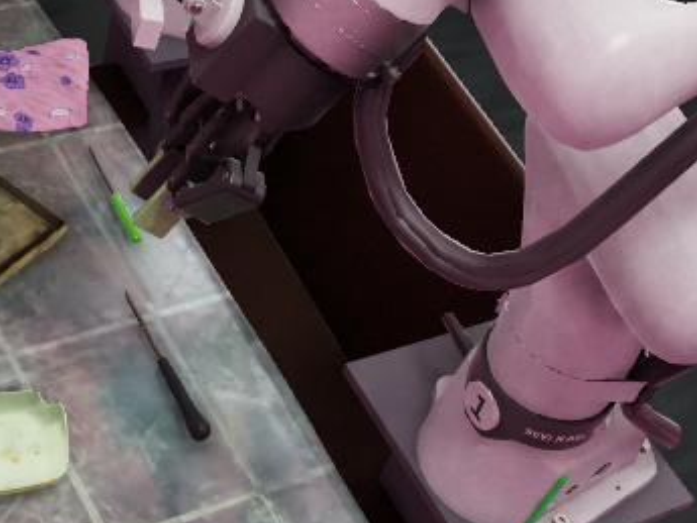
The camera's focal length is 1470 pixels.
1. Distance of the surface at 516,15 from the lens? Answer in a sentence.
Its depth is about 0.81m.
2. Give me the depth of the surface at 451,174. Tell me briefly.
Close to 1.53m.
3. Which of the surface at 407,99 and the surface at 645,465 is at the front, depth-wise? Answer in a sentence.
The surface at 645,465 is nearer.
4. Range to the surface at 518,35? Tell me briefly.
0.81m from the camera.
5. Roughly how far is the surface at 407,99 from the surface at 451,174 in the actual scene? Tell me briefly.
About 0.10m, straight-line.
